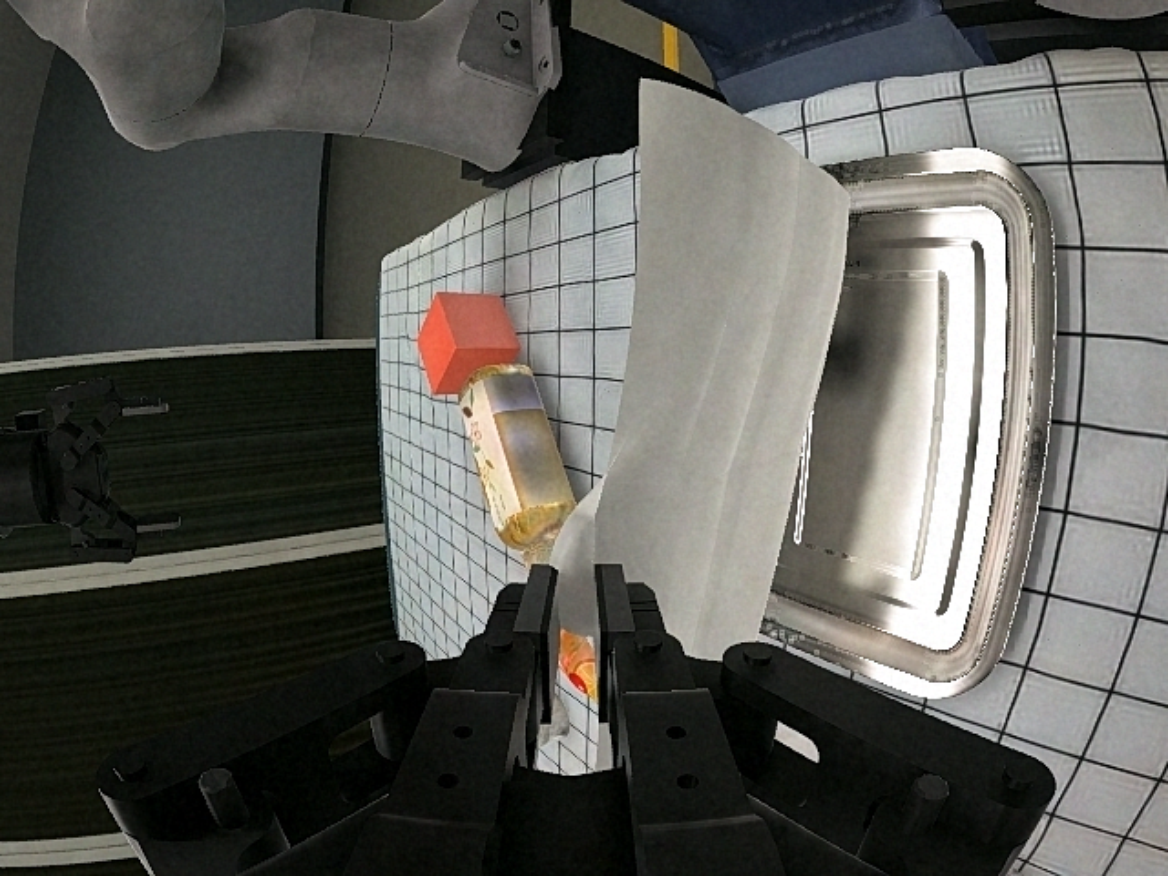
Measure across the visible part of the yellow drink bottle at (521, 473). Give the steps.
True span ~ 15.6 cm
Edge pixels: (485, 366), (545, 545)
Apparent span = sqrt((545 - 485)**2 + (545 - 366)**2) = 189 px
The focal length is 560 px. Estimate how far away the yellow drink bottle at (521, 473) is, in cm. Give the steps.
Distance from the camera = focal length * true span / apparent span = 560 * 15.6 / 189 = 46.2 cm
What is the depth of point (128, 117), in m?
0.277
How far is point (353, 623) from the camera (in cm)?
103.0
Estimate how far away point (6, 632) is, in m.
0.613
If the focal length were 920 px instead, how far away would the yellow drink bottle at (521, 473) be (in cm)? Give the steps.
Distance from the camera = focal length * true span / apparent span = 920 * 15.6 / 189 = 75.9 cm
